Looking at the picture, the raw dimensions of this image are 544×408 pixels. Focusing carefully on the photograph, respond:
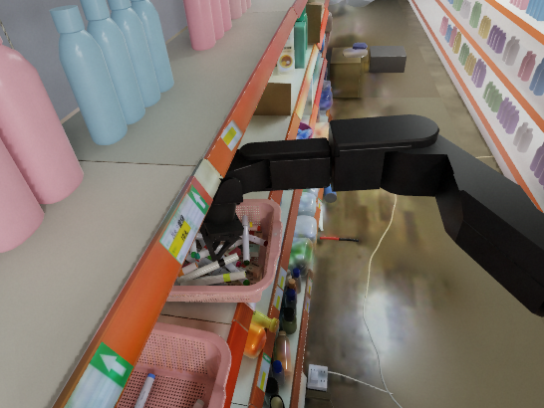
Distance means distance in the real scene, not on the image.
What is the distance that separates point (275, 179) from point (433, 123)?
267 mm

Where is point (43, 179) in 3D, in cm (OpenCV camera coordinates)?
(-26.6, -2.8, 41.0)

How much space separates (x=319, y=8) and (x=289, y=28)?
43.96 inches

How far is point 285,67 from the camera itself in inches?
68.49

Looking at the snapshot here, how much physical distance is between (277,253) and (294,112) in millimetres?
809

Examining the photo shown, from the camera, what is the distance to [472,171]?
522 mm

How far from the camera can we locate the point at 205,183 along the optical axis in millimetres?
454

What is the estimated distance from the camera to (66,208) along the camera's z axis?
42.5 centimetres

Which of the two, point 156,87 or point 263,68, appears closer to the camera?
point 156,87

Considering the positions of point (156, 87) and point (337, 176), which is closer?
point (337, 176)

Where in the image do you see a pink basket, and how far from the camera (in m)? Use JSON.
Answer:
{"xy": [214, 349], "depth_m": 0.592}

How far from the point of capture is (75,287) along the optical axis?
0.33m

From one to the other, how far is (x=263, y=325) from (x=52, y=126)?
0.84m

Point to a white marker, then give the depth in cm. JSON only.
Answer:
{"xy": [194, 275], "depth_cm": 73.0}

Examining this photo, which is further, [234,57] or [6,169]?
[234,57]

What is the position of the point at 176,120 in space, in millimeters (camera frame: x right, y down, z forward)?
(-157, -137, 588)

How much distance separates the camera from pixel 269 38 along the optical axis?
3.032 ft

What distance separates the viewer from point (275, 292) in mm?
1202

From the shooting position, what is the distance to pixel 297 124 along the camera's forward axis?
135.1 cm
